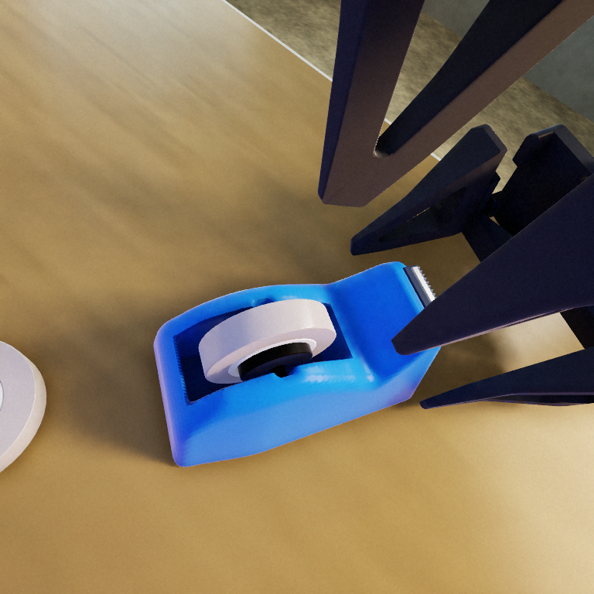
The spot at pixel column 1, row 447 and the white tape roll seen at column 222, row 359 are 2.9 in apart.
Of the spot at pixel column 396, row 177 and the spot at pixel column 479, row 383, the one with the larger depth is the spot at pixel column 479, row 383.
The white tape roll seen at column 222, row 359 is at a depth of 3.8 in.
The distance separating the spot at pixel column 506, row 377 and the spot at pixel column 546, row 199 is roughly 3.8 in.
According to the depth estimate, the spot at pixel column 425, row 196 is 6.3 in from the camera.
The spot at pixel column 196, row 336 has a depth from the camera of 4.6 in.
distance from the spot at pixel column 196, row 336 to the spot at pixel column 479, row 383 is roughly 4.3 in
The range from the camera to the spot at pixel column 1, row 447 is 4.1 in.
